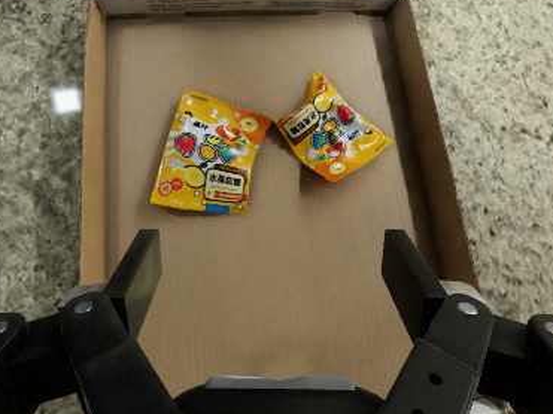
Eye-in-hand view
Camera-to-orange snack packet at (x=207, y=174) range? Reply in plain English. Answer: It's about 31.2 centimetres away.
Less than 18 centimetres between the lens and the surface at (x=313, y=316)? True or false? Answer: False
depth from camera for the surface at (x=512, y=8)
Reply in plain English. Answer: Around 40.5 centimetres.
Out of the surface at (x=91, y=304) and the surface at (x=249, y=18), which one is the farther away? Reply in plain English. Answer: The surface at (x=249, y=18) is further.
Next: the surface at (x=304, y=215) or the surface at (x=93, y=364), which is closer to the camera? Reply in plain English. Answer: The surface at (x=93, y=364) is nearer the lens.
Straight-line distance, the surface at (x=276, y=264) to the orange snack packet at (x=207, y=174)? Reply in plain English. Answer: Just about 10.5 centimetres.
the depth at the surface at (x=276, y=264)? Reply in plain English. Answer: It's about 33.8 centimetres away.
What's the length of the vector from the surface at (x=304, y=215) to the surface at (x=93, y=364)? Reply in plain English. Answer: approx 27.6 centimetres
